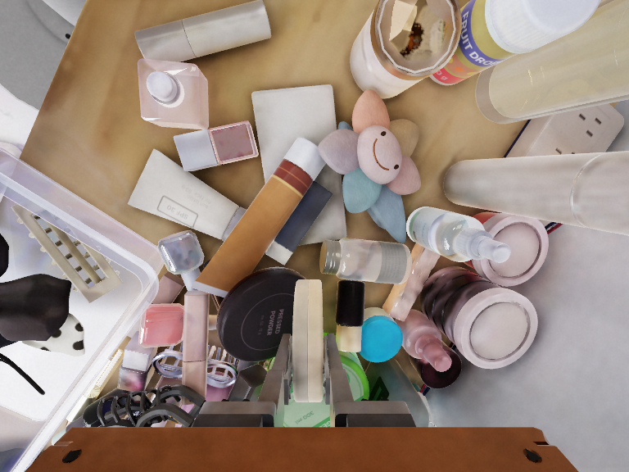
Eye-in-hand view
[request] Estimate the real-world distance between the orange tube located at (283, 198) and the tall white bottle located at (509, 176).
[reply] Close to 168 mm.
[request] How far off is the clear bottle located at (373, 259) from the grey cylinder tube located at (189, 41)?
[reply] Looks like 225 mm.
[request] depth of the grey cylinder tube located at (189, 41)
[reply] Close to 218 mm.
